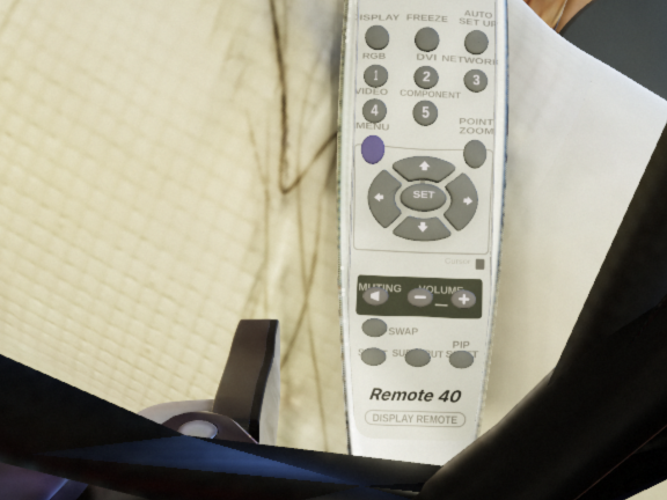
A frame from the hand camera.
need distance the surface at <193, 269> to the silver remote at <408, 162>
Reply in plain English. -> Straight-line distance, the surface at <193, 269> to the silver remote at <408, 162>: 7.5 centimeters.
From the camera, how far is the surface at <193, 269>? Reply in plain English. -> From the lens, the surface at <193, 269> is about 27.5 centimeters away.
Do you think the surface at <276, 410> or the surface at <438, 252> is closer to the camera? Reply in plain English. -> Looking at the surface at <276, 410> and the surface at <438, 252>, what sits nearer the lens is the surface at <276, 410>.
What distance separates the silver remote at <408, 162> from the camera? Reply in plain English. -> The silver remote at <408, 162> lies at roughly 24.6 centimeters from the camera.
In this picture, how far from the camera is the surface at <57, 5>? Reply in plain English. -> The surface at <57, 5> lies at roughly 27.1 centimeters from the camera.
